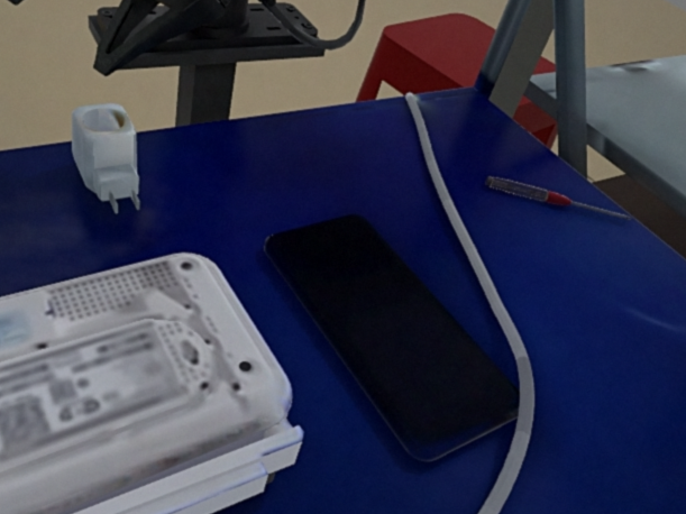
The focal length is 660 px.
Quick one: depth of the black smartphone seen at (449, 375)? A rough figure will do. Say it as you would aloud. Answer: thirty-eight centimetres
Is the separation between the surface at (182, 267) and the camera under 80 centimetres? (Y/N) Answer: Y
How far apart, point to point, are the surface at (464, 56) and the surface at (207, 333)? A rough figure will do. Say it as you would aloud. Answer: one hundred four centimetres
